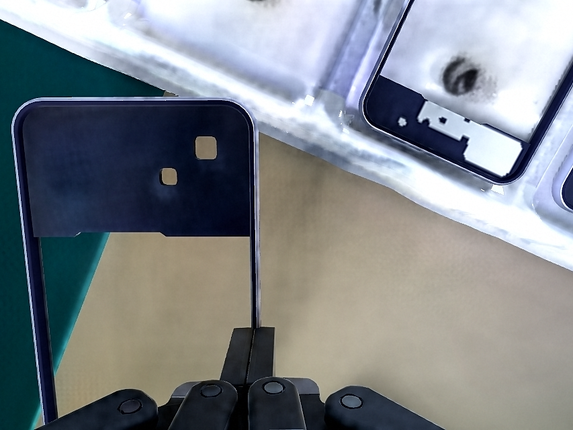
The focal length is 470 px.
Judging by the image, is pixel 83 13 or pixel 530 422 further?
pixel 530 422

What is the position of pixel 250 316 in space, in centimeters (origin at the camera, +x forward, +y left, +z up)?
(25.8, 2.0, -5.5)

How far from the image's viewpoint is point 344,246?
0.25 m

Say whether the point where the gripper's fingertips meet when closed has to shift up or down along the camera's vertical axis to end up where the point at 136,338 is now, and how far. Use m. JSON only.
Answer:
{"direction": "down", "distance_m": 0.021}

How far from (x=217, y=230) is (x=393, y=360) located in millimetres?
154

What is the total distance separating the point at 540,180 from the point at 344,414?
14.8cm

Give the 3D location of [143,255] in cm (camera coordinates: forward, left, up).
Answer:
(25.5, 7.7, -2.2)

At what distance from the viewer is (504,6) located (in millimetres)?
191

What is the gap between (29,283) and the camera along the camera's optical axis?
0.15 metres

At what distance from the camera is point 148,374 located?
26.6cm

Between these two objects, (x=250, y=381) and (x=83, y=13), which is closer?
(x=250, y=381)

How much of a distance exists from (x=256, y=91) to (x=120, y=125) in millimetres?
63

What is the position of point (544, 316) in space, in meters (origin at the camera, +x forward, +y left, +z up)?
(0.253, -0.138, -0.054)

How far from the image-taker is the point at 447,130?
7.72 inches

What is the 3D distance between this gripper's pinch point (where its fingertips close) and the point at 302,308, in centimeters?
9.9

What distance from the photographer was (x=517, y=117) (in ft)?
0.66

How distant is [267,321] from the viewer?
0.848 feet

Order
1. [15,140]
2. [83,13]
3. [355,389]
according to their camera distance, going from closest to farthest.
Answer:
[355,389]
[15,140]
[83,13]

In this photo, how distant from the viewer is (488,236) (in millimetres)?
247

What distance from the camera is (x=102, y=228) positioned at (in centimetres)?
15.2

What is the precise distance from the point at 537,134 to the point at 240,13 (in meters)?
0.13

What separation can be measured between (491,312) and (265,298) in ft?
0.40

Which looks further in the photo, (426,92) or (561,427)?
(561,427)

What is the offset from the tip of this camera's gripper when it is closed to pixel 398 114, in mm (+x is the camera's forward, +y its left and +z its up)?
(35, -56, 89)

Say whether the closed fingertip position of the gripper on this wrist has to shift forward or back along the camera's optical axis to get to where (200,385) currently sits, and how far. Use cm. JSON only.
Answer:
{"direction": "back", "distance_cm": 4.6}

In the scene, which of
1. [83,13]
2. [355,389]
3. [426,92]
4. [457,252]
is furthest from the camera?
[457,252]

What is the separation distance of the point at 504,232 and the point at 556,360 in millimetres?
96
